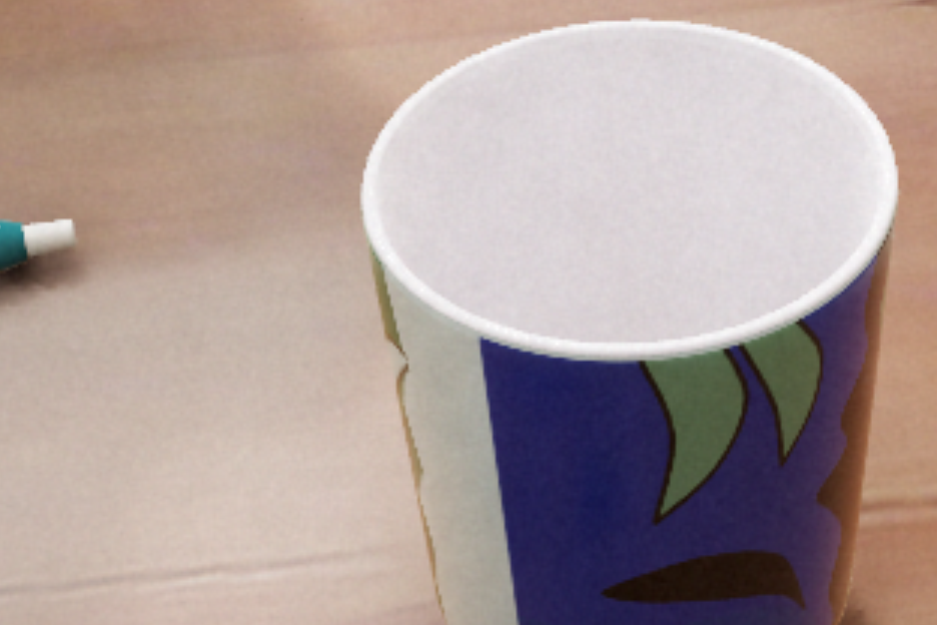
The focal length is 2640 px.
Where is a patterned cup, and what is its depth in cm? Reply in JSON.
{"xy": [668, 347], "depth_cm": 37.3}
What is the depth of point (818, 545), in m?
0.421
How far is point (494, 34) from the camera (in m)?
0.602
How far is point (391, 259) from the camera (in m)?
0.391
